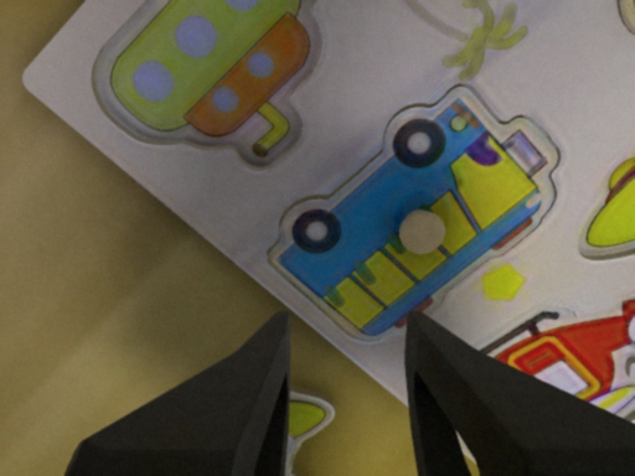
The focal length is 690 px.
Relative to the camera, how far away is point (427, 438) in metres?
0.14

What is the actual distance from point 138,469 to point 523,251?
14.4 cm

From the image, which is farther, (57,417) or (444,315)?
(57,417)

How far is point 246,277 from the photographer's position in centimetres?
20.3

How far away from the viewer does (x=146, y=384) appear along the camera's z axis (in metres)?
0.22

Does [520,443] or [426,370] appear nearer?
[520,443]

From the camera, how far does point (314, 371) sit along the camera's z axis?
218 mm

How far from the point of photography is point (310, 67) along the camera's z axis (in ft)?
0.57

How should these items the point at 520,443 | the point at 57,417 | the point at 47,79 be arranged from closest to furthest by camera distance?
the point at 520,443
the point at 47,79
the point at 57,417

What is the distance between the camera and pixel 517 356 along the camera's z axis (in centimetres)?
21.4

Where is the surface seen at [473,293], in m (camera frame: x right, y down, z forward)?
(0.045, 0.016, 0.200)

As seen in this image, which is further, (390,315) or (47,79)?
(390,315)

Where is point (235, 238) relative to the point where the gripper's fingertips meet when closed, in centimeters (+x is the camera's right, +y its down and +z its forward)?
(-3.0, -2.2, 3.6)

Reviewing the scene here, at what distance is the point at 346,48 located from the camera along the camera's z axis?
0.556ft

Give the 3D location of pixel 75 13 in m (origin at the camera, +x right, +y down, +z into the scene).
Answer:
(-0.058, -0.054, 0.164)

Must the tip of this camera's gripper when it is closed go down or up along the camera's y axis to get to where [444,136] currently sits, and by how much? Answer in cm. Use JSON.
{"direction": "up", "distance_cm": 4.9}

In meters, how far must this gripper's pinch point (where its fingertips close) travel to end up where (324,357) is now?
0.06

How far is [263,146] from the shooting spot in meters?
0.18

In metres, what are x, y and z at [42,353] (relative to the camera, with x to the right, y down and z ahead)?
(-0.085, 0.036, 0.213)

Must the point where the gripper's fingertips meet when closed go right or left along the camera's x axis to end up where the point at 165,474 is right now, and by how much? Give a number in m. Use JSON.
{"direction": "left", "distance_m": 0.024}

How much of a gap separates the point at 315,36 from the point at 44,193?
8.7 centimetres

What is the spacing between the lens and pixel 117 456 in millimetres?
77

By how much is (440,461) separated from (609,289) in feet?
0.32

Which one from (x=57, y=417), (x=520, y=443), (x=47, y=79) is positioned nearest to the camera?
(x=520, y=443)

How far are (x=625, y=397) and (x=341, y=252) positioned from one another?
10.8 centimetres

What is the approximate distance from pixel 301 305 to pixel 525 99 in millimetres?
84

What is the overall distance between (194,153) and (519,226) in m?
0.09
